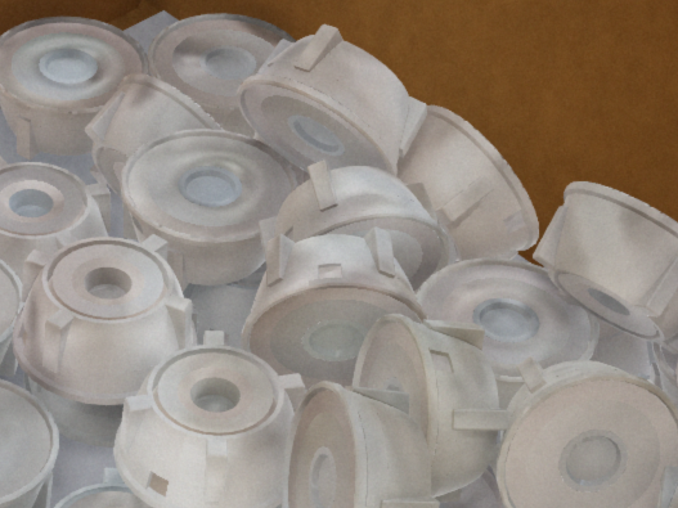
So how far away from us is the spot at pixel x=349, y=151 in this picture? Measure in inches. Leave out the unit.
21.7
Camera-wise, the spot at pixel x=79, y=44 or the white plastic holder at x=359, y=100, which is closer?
white plastic holder at x=359, y=100
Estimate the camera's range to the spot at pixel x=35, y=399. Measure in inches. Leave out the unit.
20.9
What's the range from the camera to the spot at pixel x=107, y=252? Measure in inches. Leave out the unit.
21.4
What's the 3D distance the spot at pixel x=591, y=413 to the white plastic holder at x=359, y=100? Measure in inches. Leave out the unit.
3.3
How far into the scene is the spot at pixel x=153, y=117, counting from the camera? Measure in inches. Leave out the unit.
23.0
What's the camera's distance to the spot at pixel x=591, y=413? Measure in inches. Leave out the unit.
19.8
